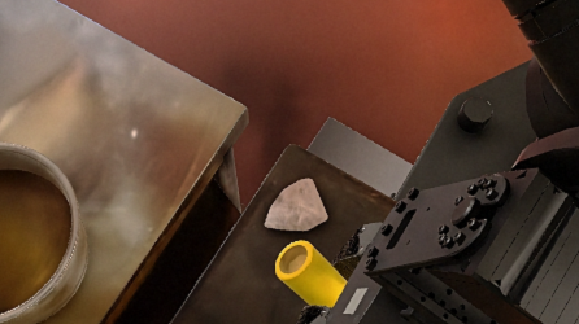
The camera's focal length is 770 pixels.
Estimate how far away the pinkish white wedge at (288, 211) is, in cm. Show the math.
Real size ~ 5.8 cm
Edges: (264, 224), (319, 197)
Size in pixels = sqrt((319 - 264)**2 + (224 - 197)**2) = 61 px
Depth = focal length * real size / size in pixels = 770 * 5.8 / 61 = 73.2 cm
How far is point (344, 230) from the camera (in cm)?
71.5
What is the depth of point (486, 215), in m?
0.277
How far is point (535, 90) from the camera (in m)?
0.315
